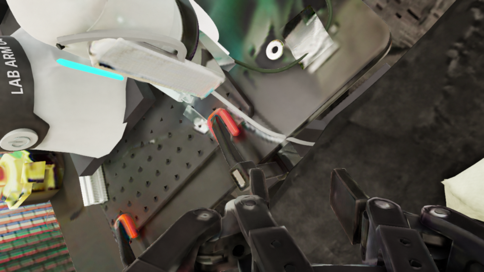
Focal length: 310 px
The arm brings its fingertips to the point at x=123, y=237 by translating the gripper 197 millimeters left, 179 millimeters down and 220 millimeters forward.
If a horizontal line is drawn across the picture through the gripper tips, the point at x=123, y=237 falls below it.
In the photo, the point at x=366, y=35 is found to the right of the gripper.
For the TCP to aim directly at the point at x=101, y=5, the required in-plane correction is 114 millimeters left and 97 millimeters up.
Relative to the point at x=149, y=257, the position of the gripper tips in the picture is higher.
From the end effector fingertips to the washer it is 208 millimeters.
